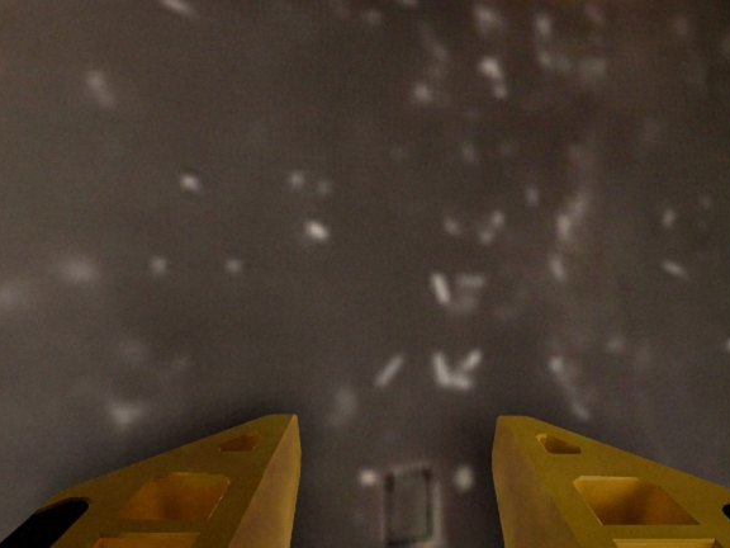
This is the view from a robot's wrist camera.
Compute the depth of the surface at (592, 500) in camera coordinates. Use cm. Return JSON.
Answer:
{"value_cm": 7.1}
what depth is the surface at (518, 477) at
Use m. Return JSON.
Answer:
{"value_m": 0.079}
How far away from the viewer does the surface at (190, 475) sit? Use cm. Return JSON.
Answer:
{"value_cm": 7.2}
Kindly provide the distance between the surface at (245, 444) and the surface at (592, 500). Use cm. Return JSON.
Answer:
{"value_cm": 5.2}
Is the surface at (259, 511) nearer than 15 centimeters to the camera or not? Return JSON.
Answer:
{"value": true}
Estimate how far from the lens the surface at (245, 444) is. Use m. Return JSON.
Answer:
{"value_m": 0.083}
